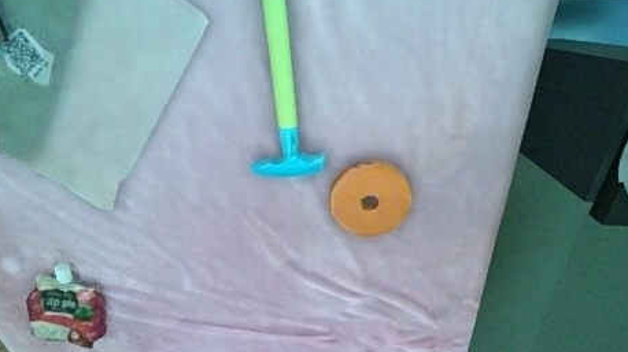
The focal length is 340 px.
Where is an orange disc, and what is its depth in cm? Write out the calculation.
Location: (353, 184)
Endpoints: (329, 198), (411, 198)
Apparent size = 411 − 329 = 82 px
Real size ≈ 8.7 cm
Depth = focal length × real size ÷ apparent size = 340 × 8.7 ÷ 82 = 36.1 cm
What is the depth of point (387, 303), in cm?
45.6
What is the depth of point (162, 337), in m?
0.512
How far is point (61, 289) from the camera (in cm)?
44.5
